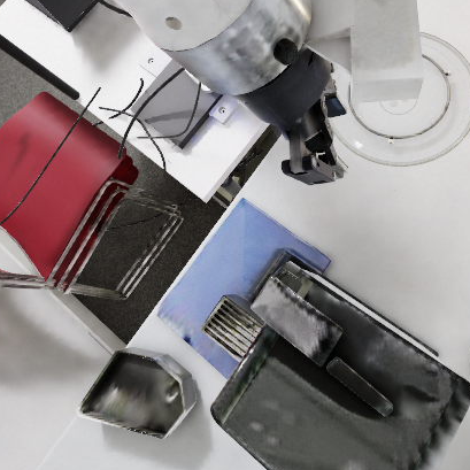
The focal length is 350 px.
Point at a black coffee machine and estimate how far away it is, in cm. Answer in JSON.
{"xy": [392, 388], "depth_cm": 32.5}
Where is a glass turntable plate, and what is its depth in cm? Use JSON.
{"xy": [463, 83], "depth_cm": 61.8}
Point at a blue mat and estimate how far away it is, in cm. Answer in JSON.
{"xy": [225, 256], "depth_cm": 61.6}
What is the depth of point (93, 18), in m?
0.983
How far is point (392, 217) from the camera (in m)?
0.595
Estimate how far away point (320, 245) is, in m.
0.602
